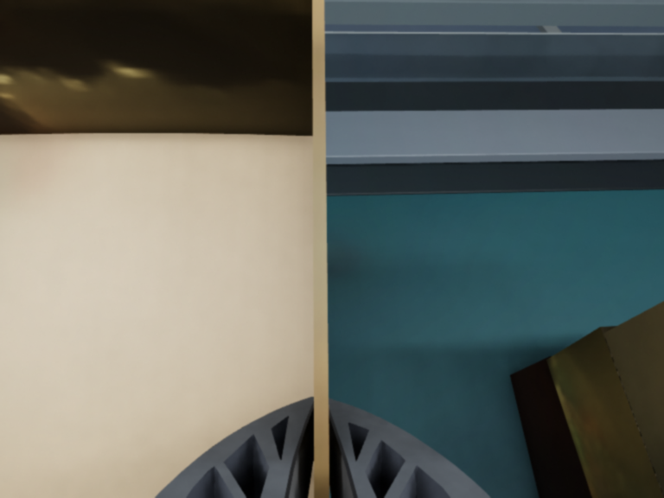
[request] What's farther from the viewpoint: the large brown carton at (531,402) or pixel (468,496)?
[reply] The large brown carton at (531,402)
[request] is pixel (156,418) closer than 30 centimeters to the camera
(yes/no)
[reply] Yes
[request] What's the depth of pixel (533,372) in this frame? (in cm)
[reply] About 38.4 centimeters
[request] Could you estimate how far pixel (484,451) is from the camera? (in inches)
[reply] About 15.5 inches
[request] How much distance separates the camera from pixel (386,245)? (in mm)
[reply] About 495 millimeters
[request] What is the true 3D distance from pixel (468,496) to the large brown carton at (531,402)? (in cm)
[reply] About 37.4 centimeters
